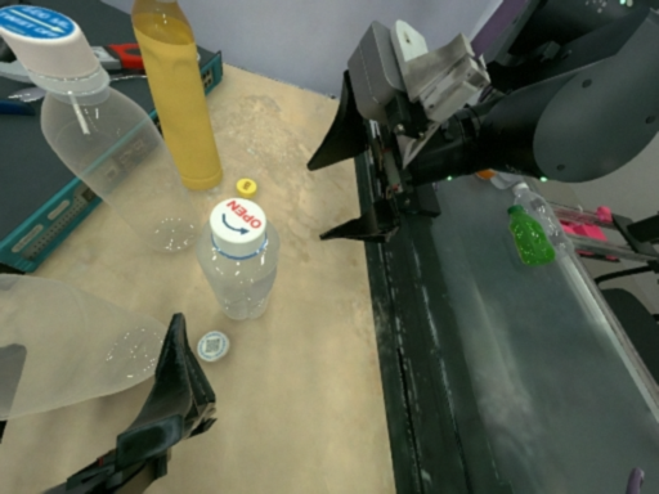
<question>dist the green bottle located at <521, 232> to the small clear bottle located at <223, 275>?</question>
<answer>0.599 metres</answer>
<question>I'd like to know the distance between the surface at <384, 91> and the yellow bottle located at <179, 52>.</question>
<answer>0.199 metres</answer>
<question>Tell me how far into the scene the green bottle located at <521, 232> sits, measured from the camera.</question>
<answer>0.478 metres</answer>
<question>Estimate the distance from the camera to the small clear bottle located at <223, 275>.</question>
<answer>0.136 metres</answer>
